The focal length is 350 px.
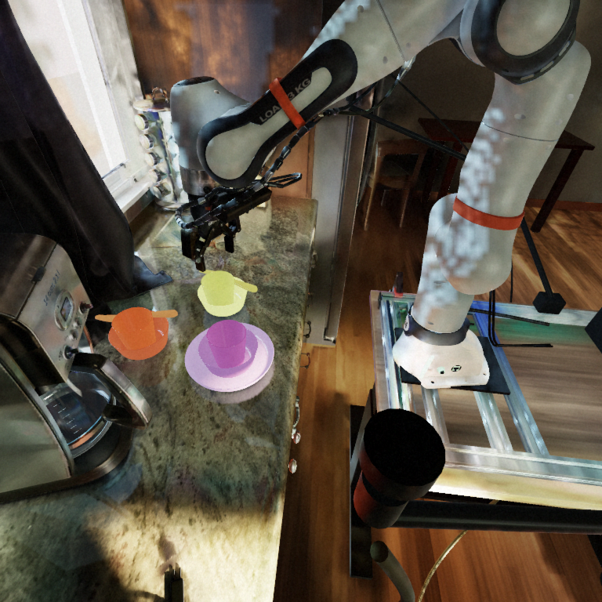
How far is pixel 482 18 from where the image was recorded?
38.6cm

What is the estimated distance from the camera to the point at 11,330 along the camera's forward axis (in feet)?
1.18

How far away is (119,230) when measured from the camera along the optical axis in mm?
870

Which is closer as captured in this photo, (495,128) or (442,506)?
(442,506)

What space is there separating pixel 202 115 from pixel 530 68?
45.1 centimetres

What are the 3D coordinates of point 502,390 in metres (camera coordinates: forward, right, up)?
(0.787, 0.458, -0.205)

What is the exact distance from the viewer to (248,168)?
1.663 ft

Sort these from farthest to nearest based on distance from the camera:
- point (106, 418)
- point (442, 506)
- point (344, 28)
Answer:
point (106, 418) > point (344, 28) > point (442, 506)

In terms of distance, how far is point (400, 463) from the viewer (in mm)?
155

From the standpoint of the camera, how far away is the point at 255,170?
1.688 ft

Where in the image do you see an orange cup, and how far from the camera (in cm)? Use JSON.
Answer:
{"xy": [139, 332], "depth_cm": 68.5}

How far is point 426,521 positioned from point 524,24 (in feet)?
1.60

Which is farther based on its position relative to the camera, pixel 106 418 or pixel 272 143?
pixel 106 418

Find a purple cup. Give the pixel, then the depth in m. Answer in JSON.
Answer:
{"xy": [223, 336], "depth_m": 0.726}

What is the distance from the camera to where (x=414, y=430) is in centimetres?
16.8

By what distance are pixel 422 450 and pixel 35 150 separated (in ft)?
2.71

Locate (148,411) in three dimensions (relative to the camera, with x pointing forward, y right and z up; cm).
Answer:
(55.3, -24.4, -17.6)

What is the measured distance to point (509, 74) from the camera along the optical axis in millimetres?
424

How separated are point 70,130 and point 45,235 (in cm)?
24.2
